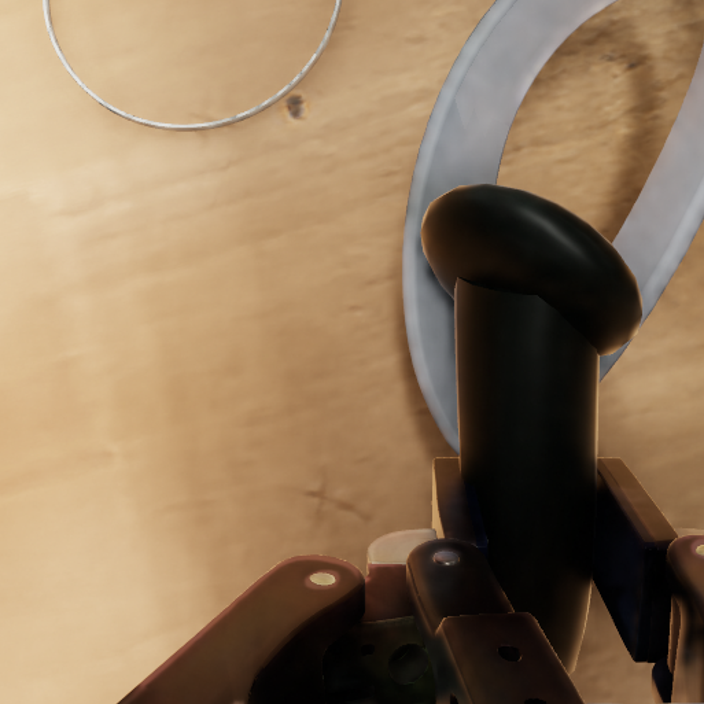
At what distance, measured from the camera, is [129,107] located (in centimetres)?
22.5

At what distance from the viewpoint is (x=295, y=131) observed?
0.721ft

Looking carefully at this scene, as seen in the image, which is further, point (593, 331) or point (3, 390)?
point (3, 390)

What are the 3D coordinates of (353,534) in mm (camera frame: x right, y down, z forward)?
(0, 45, 207)

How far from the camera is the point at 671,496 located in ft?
0.654

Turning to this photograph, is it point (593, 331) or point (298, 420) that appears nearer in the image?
point (593, 331)

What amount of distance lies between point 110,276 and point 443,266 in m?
0.106

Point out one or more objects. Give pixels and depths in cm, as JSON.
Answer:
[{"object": "black handle", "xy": [474, 255], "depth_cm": 14.1}]

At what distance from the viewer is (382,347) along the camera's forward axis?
0.692ft

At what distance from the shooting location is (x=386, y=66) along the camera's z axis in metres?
0.219

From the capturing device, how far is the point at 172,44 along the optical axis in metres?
0.226

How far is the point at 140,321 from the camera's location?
0.219 metres

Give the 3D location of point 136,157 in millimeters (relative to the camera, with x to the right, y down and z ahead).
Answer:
(-56, -51, 224)

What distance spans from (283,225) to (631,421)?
0.099 meters

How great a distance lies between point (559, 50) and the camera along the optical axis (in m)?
0.215

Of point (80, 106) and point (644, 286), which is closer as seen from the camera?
point (644, 286)

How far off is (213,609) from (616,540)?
0.348 ft

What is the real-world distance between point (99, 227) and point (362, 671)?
146mm
